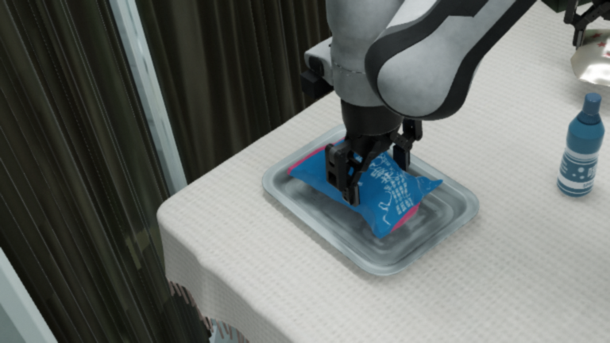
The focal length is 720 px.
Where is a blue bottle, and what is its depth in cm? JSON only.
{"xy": [573, 183], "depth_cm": 93.1}
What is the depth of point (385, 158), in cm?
92.7
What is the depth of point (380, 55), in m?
0.644
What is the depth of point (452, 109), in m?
0.654
